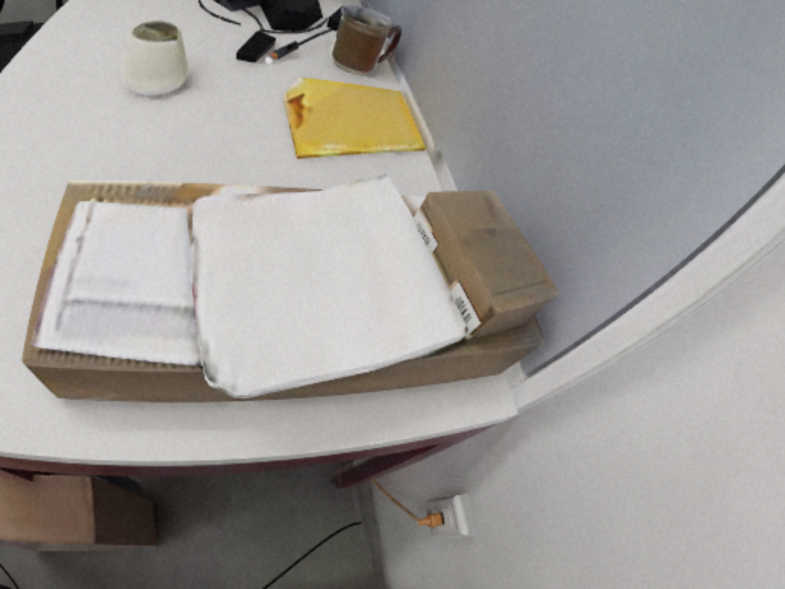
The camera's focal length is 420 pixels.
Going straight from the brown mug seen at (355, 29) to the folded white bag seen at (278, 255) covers 535 millimetres.
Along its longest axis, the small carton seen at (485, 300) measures 134 millimetres.
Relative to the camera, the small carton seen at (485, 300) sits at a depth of 321 millimetres.
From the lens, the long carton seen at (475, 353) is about 355 millimetres away.
